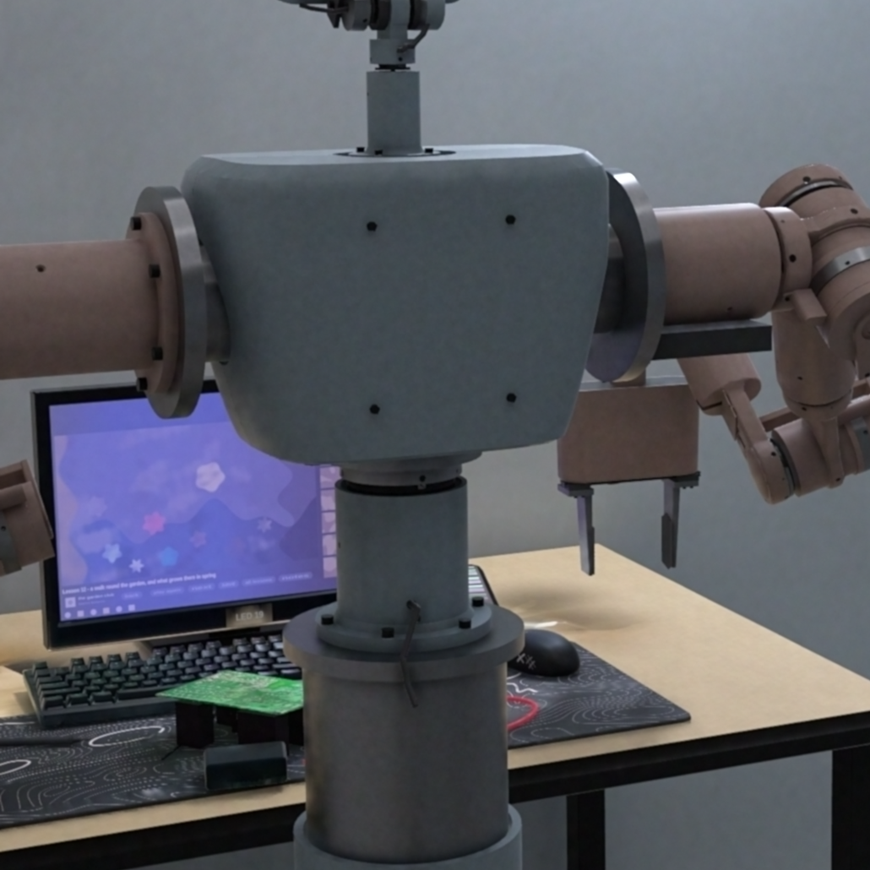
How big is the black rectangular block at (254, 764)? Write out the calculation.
Actual size ≈ 7.4 cm
Opposite edges: (204, 769), (287, 761)
Size in the image = √((287 - 204)² + (769 - 761)²) = 83 px
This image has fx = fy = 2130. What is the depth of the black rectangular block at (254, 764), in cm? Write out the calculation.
Distance = focal length · actual size / size in the image = 2130 · 7.4 / 83 = 189.9 cm
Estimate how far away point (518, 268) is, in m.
1.529
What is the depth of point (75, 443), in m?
2.222
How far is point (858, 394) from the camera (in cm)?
208.3
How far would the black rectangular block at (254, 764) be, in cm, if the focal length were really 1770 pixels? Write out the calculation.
Distance = focal length · actual size / size in the image = 1770 · 7.4 / 83 = 157.8 cm
